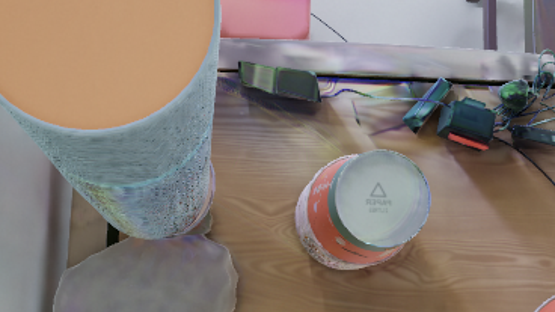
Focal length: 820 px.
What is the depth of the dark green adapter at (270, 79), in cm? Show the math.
Real size ≈ 13.2 cm
Edge pixels: (238, 74), (319, 87)
Size in the image = √((319 − 238)² + (87 − 74)²) = 82 px
Depth = focal length × real size ÷ size in the image = 820 × 13.2 ÷ 82 = 132.0 cm
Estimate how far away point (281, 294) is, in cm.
129.9
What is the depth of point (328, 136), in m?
1.347
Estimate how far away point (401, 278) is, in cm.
132.2
